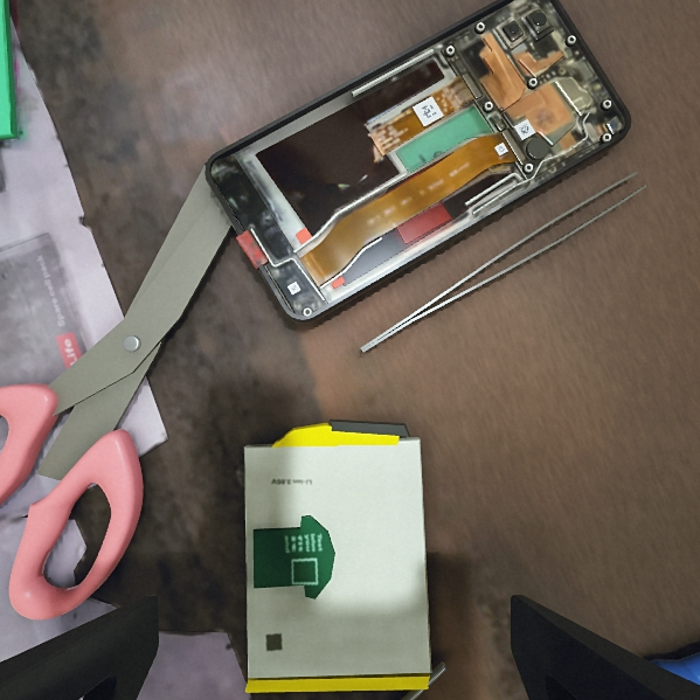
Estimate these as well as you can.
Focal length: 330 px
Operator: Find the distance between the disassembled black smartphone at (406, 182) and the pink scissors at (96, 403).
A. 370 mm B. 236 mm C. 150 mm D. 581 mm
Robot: C.
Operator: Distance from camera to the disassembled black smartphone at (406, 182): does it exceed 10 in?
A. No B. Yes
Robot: A.
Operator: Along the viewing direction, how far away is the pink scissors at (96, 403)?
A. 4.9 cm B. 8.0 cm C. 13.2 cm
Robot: C.
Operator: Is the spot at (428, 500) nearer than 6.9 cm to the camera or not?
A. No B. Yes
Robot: A.
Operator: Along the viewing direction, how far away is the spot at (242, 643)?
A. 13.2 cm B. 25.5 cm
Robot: A.
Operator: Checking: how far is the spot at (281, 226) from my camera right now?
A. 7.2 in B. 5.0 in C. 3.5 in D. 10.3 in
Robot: B.
